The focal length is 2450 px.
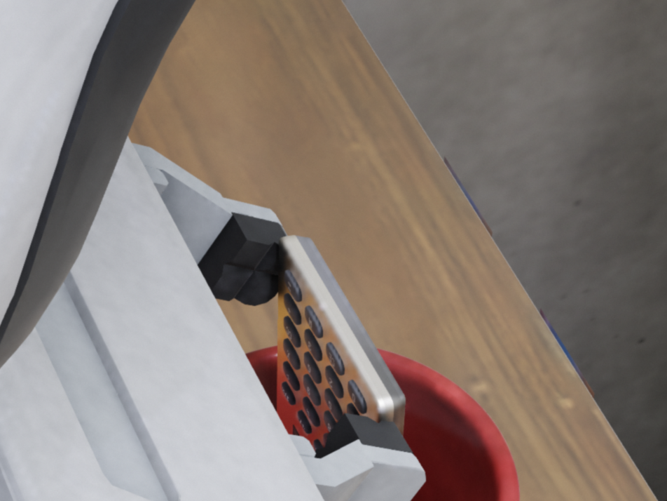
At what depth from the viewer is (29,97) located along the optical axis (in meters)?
0.284

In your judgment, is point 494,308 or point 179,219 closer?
point 179,219

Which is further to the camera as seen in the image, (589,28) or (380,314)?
(589,28)

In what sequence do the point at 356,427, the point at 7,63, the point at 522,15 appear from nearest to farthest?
the point at 7,63 → the point at 356,427 → the point at 522,15

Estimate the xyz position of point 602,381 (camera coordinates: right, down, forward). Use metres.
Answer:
(0.182, 0.088, 1.656)

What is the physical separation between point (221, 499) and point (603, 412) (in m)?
1.255

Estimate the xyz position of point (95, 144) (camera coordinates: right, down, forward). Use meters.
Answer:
(-0.029, -0.013, 0.300)

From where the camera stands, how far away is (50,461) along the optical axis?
0.423m

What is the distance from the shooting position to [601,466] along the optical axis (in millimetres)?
680

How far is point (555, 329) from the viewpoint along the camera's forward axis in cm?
159.8

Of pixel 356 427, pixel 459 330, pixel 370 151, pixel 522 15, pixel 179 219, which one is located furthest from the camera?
pixel 522 15

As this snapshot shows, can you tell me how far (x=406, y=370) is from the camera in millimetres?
596

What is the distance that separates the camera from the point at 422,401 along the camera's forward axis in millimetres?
597

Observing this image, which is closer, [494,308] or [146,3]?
[146,3]

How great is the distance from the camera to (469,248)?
739 mm

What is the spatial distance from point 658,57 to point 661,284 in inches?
8.06

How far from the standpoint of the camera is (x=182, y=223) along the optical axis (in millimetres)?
552

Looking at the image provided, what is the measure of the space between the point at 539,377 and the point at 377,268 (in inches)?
2.46

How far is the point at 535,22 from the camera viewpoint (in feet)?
4.587

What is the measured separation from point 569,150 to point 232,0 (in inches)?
27.16

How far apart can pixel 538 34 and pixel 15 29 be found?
1143 mm

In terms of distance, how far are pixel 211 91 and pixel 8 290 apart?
0.487 meters

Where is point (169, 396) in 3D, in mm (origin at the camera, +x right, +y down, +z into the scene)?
(-31, 27, 461)
